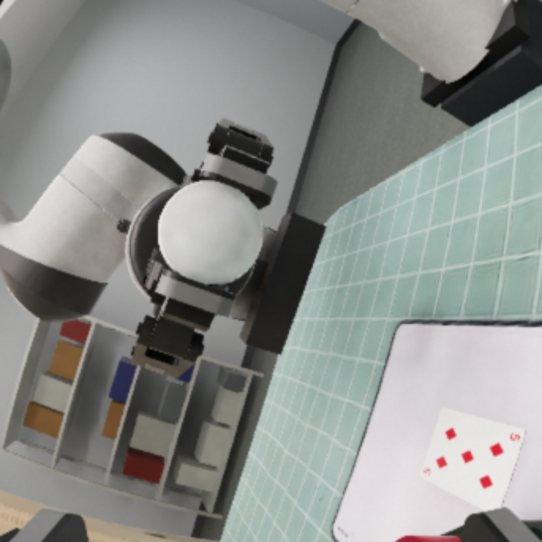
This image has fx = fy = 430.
[INFO] the point at [264, 338] camera distance: 27.2cm
[INFO] range to the point at [367, 515]: 32.3cm
[INFO] farther target (the playing card located at [462, 451], the point at [340, 286]): the point at [340, 286]
[INFO] range the point at [340, 286] to the playing card located at [462, 451]: 33.9cm
